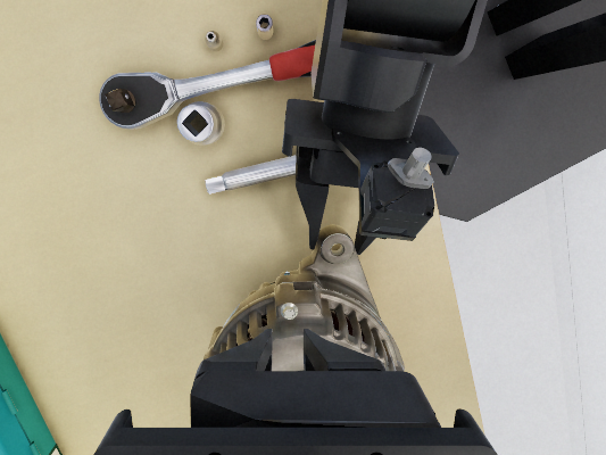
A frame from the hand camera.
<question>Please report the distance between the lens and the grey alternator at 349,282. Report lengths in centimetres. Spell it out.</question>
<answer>Twenty-nine centimetres</answer>
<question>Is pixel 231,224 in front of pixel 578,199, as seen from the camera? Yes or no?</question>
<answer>Yes</answer>
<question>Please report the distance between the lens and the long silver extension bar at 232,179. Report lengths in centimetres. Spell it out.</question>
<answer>Thirty-one centimetres</answer>
